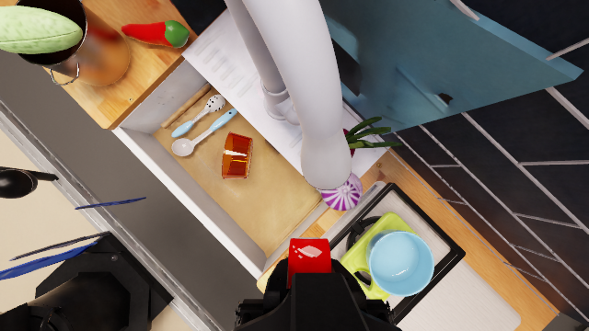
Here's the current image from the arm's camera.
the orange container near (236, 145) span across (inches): 2
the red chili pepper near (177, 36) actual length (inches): 4
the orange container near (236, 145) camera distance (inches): 12
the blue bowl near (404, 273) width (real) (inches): 3
